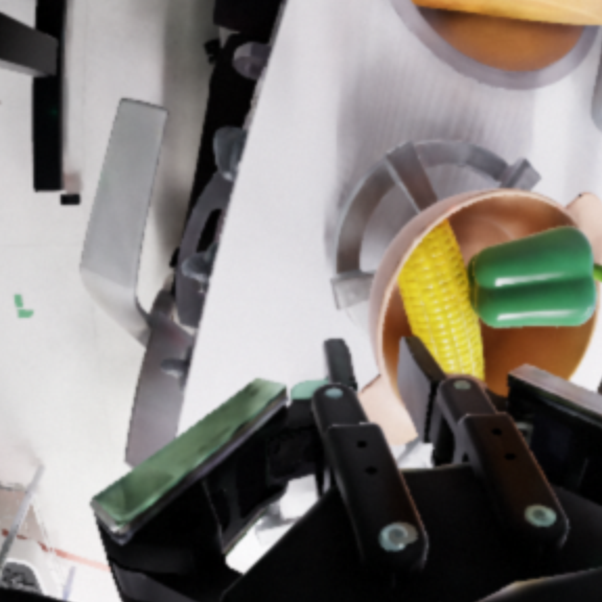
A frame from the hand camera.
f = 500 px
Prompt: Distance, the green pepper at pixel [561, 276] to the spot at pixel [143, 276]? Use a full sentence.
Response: Going straight from the green pepper at pixel [561, 276] to the spot at pixel [143, 276] covers 108.5 cm.

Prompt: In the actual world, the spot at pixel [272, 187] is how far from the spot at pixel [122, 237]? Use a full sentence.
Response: The spot at pixel [122, 237] lies at a distance from the spot at pixel [272, 187] of about 28.2 cm.

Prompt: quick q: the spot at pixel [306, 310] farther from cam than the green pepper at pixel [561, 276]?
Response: Yes.

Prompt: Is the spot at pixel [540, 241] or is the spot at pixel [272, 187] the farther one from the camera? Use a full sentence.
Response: From the camera's viewpoint, the farther of the spot at pixel [540, 241] and the spot at pixel [272, 187] is the spot at pixel [272, 187].

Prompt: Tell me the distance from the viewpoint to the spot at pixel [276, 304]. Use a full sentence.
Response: In camera coordinates, the spot at pixel [276, 304] has a depth of 27.8 cm.

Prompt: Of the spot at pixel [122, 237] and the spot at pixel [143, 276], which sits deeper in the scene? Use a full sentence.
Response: Of the spot at pixel [122, 237] and the spot at pixel [143, 276], the more distant from the viewpoint is the spot at pixel [143, 276].

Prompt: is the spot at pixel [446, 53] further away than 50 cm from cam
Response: No.

